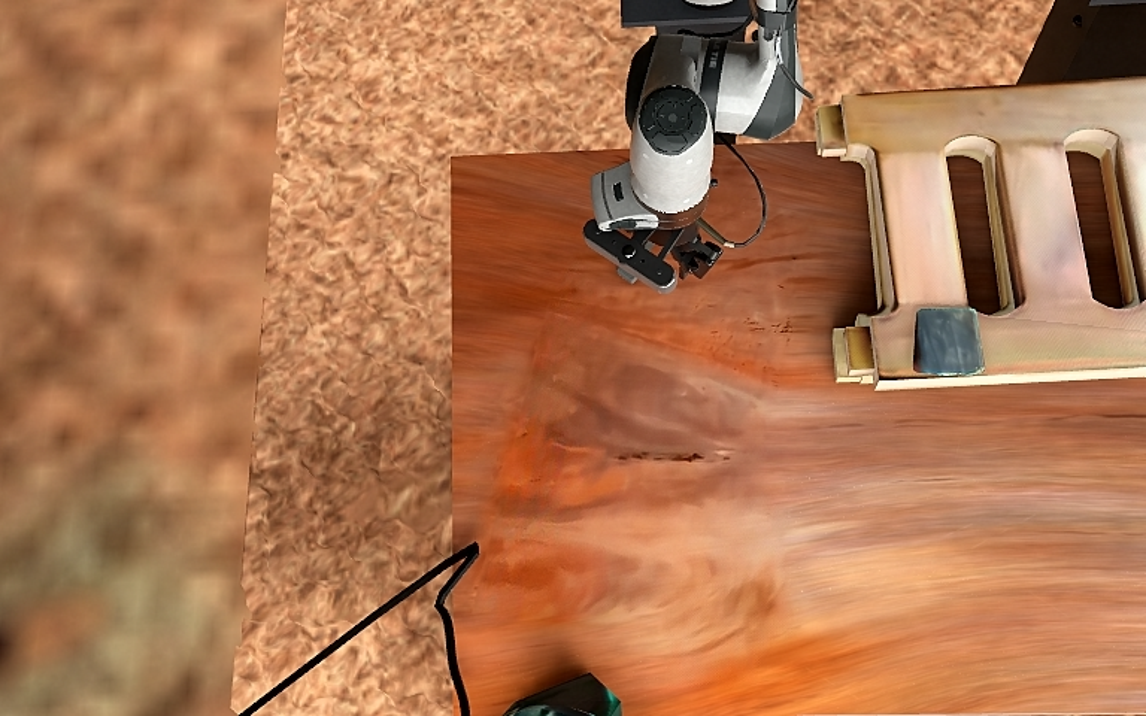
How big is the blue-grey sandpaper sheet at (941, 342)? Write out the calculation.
True size ≈ 7.8 cm
Endpoints: (915, 342), (981, 342)
Apparent size = 981 - 915 = 66 px
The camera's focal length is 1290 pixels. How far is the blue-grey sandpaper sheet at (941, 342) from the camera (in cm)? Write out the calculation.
Depth = focal length × true size / apparent size = 1290 × 7.8 / 66 = 152.5 cm
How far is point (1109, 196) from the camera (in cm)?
166.7
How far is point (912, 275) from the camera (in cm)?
159.0
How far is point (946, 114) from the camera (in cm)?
166.3
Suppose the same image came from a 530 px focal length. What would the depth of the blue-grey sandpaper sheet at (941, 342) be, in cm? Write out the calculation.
Depth = focal length × true size / apparent size = 530 × 7.8 / 66 = 62.6 cm
